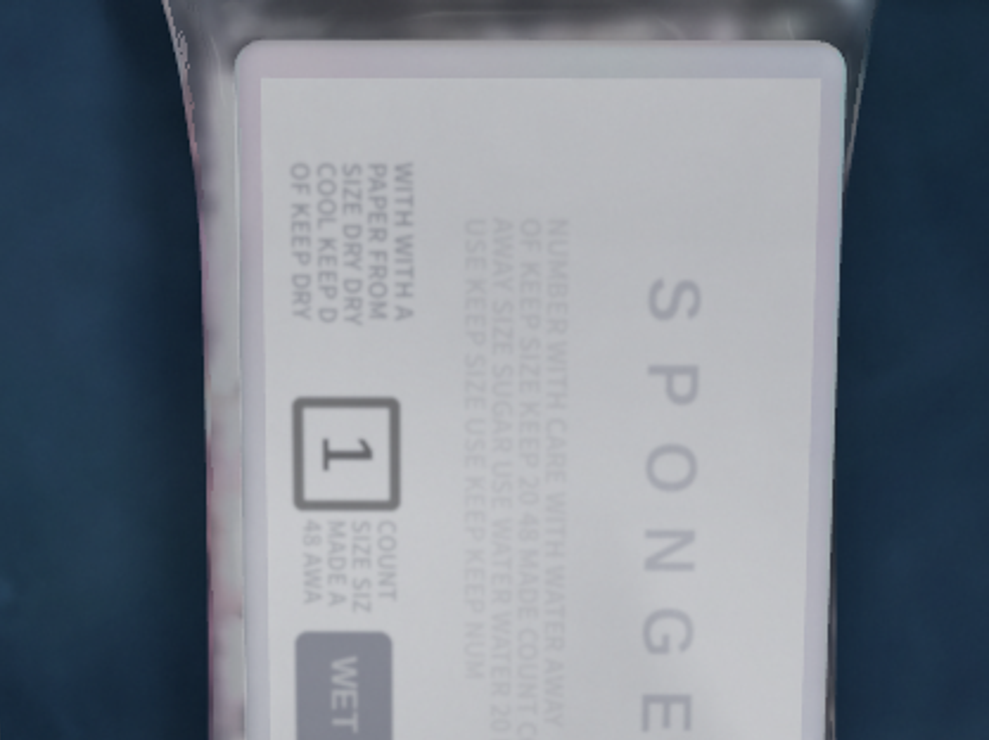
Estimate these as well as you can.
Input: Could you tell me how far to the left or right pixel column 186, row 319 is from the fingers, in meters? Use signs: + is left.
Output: +0.042
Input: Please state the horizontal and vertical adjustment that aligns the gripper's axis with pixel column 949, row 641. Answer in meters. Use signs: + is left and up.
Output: -0.060, -0.031
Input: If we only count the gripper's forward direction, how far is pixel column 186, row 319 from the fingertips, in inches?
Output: 3.6
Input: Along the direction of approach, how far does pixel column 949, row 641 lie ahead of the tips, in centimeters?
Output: 8.6
